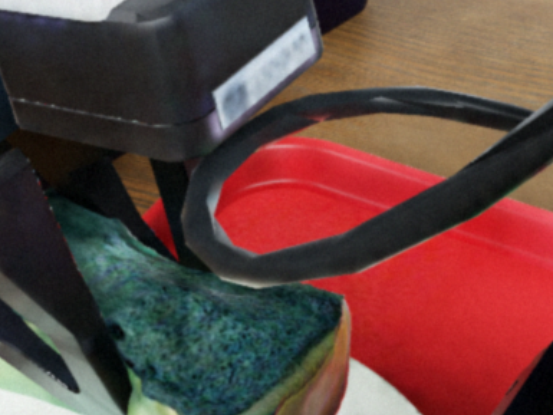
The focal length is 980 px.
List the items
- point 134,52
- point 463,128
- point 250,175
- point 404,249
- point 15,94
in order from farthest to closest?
point 463,128
point 250,175
point 15,94
point 134,52
point 404,249

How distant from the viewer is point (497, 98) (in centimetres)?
48.7

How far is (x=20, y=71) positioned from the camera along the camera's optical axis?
0.158 metres

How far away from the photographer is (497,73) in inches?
19.85

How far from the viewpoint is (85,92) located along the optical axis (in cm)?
15.2

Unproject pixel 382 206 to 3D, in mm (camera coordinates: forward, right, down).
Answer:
(420, 46, -1)

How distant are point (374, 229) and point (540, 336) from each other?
276 millimetres

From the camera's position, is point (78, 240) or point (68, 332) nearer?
point (68, 332)

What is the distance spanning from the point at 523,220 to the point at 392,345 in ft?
0.263

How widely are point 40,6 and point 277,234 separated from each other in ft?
0.887

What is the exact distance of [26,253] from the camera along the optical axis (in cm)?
19.5

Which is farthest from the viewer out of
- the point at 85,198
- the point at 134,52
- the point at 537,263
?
the point at 537,263

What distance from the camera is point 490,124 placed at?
17.8 cm

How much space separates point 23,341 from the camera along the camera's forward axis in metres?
0.231

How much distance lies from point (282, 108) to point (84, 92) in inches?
1.36

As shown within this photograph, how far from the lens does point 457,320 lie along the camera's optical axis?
37.0 cm

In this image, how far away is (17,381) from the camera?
0.794 feet

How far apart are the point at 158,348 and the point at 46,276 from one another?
0.038 m

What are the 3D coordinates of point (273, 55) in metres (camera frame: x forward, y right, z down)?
(0.159, 0.000, -0.025)

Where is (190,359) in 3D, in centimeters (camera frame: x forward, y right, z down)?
(22.1, -1.9, 3.4)

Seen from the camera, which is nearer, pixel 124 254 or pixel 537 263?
pixel 124 254

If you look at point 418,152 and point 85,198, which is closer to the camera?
point 85,198

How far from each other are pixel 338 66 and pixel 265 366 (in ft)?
1.051
